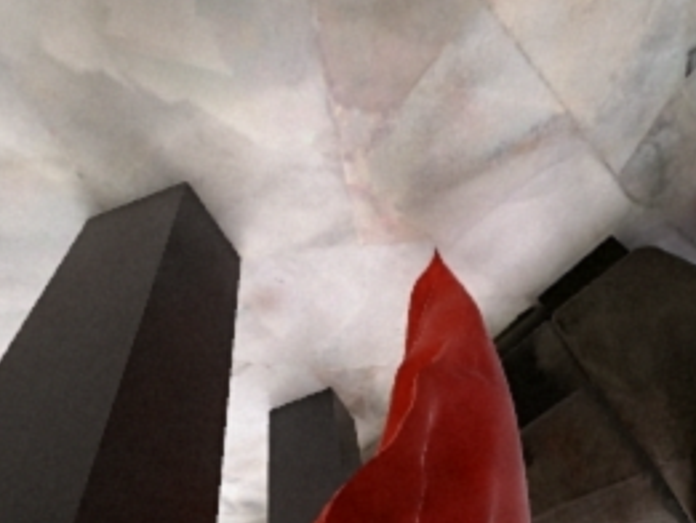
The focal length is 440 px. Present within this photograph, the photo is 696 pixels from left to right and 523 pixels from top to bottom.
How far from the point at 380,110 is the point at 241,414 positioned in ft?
2.186

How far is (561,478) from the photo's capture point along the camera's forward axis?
595 mm

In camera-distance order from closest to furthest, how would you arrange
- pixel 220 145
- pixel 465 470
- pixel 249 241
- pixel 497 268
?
pixel 465 470
pixel 220 145
pixel 249 241
pixel 497 268

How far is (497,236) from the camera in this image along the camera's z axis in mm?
729

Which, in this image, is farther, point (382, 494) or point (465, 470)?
point (465, 470)

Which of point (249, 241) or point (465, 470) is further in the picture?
point (249, 241)

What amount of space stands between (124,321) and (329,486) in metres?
0.503

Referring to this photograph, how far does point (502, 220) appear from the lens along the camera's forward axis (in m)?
0.711

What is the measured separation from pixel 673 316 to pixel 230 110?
68.2cm

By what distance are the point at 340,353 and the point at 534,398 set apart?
0.369 meters

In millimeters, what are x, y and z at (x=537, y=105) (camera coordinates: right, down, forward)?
(276, -220, 601)

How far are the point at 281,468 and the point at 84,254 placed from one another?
0.501 metres

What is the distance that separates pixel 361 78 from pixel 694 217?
2.270ft

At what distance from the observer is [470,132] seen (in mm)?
615

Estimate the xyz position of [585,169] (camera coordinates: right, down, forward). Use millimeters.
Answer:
(392, -147, 671)

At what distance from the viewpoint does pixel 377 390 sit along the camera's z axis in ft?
3.075

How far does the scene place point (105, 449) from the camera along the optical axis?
30.6 centimetres

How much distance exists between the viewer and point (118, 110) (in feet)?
1.827

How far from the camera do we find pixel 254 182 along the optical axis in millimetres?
626

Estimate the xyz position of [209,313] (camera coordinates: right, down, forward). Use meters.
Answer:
(-0.151, 0.062, 0.521)

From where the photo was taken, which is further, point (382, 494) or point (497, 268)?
point (497, 268)

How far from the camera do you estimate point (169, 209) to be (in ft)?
1.834

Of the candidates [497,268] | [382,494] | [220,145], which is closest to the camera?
[382,494]
